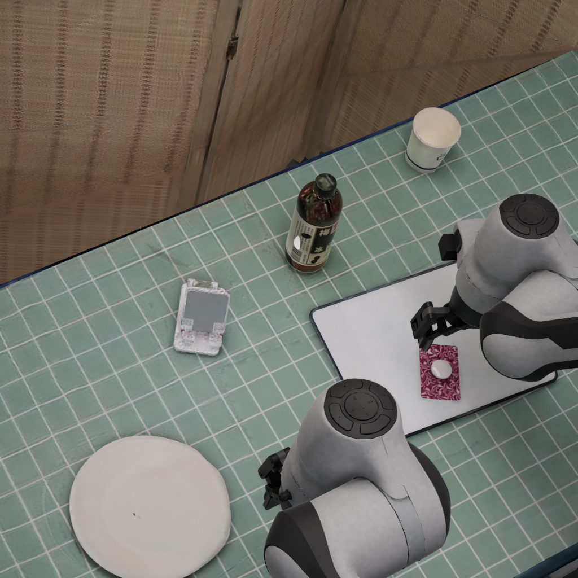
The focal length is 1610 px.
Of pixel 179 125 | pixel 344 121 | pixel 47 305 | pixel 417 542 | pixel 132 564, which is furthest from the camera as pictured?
pixel 344 121

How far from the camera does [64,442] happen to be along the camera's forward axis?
2.10 m

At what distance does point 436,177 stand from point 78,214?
0.65 m

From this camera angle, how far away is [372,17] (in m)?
2.86

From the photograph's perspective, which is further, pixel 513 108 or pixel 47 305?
pixel 513 108

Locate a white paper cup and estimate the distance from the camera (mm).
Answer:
(424, 152), 2354 mm

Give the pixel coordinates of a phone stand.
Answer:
[204,298]

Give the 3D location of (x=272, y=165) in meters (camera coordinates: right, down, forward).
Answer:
(-0.032, -0.239, 3.119)

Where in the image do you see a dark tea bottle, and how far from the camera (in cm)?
(316,220), 216.8 cm

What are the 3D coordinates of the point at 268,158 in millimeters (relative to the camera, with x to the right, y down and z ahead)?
(-39, -246, 3052)

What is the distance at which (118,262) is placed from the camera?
2.24 metres

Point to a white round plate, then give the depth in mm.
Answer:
(145, 482), 2089 mm

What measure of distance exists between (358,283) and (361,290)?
0.01m

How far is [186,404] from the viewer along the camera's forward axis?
215.6 centimetres

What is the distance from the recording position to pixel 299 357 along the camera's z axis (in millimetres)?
2220

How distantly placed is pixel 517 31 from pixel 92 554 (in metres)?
1.15

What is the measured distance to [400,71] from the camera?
114.73 inches

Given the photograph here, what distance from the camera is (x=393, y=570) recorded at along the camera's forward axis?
1.49 metres

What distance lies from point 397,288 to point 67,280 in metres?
0.47

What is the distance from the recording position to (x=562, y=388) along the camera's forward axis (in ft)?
7.44
